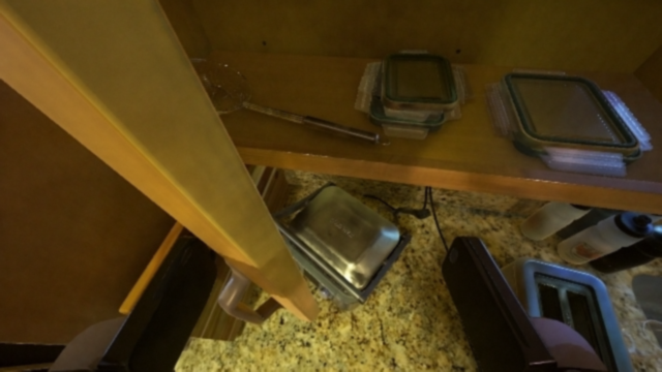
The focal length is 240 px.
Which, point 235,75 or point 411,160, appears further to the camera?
point 235,75

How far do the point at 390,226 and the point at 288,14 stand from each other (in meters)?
0.564

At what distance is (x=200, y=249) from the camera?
0.081 m

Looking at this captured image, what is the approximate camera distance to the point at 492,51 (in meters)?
0.461

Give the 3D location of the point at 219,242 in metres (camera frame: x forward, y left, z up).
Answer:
(0.071, 0.033, -0.017)

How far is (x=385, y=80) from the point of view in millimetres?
391

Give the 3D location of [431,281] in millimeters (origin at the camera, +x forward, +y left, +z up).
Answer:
(728, -306, -290)

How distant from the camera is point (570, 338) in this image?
0.188ft

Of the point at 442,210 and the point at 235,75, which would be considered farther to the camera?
the point at 442,210

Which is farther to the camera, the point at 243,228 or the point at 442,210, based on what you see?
the point at 442,210

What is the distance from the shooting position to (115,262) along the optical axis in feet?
1.483

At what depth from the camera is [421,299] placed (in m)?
0.702

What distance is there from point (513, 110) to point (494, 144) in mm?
57

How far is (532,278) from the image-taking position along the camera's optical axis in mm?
536

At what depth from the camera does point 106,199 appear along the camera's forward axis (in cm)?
42.1

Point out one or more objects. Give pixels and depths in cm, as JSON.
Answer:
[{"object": "utensil", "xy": [311, 122], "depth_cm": 37.7}, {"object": "water bottle", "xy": [580, 248], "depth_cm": 68.3}, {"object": "cupboard door", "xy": [166, 117], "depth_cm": 3.9}, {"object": "lid", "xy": [435, 80], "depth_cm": 39.0}]

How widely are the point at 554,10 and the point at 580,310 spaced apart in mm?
610

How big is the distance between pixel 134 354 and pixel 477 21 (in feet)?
1.922
